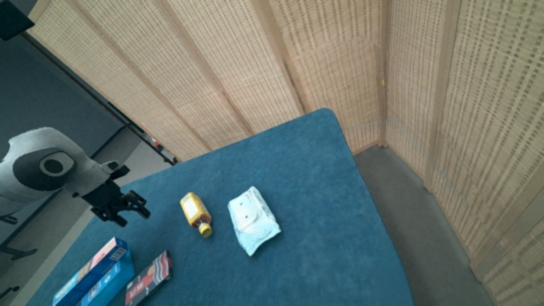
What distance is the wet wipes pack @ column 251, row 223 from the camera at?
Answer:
About 48.4 cm
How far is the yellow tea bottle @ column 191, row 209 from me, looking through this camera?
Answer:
About 64.3 cm
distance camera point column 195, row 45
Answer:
About 108.3 cm
